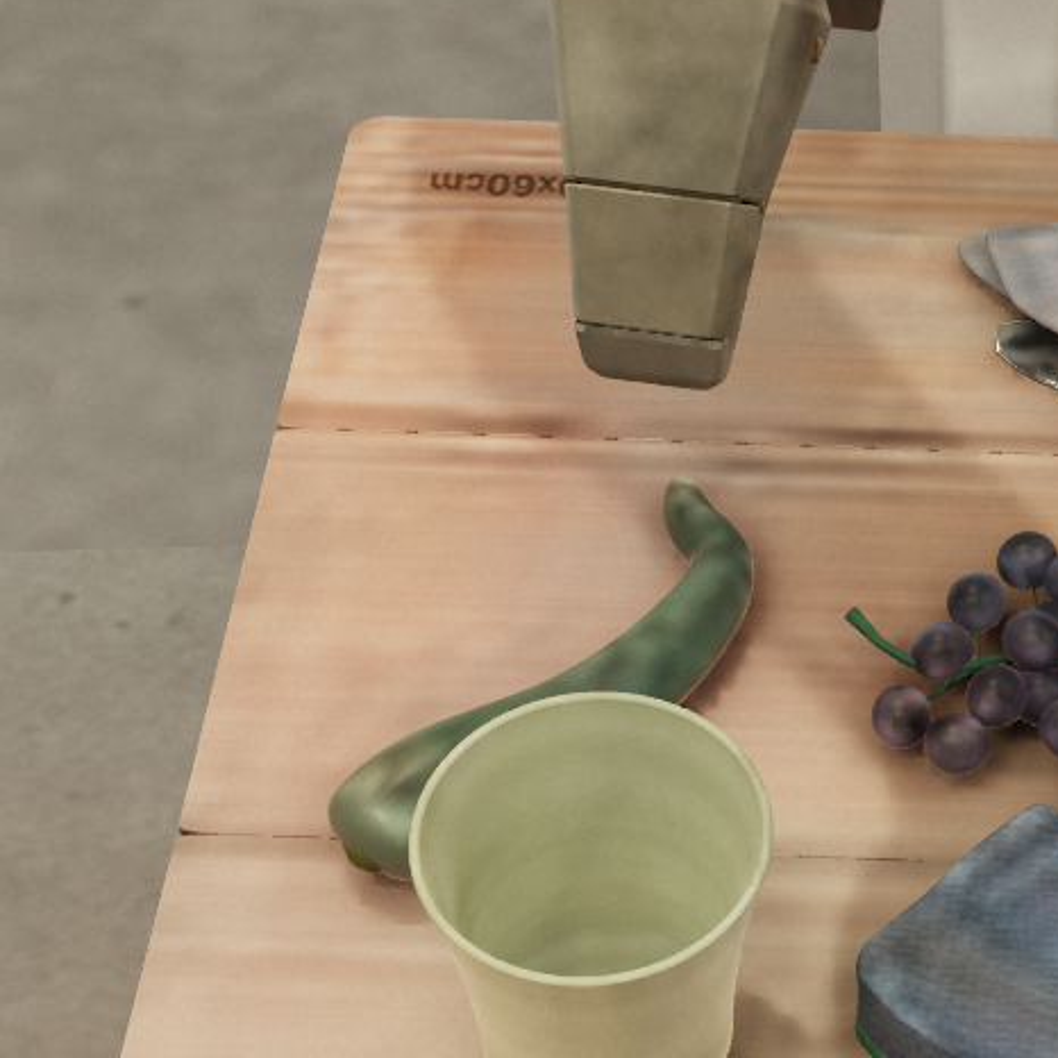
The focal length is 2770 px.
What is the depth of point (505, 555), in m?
0.784
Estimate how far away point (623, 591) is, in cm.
77.5
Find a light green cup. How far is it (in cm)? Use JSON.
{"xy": [584, 850], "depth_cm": 67.0}
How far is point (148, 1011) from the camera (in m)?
0.676
